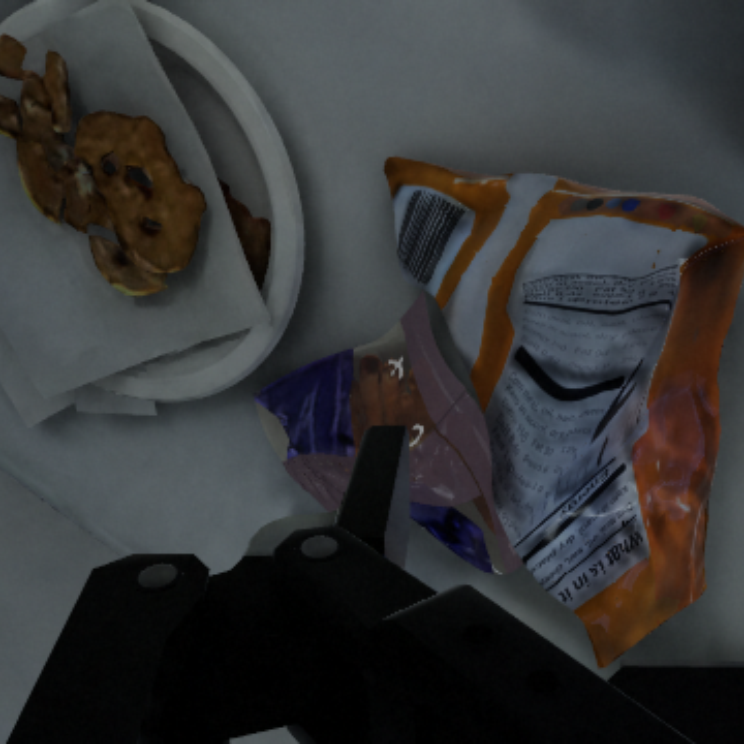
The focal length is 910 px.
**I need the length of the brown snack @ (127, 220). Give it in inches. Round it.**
2 inches

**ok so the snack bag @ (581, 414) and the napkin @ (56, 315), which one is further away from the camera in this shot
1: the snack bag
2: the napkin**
2

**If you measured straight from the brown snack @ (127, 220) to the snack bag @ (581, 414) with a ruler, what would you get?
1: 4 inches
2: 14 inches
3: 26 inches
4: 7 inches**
4

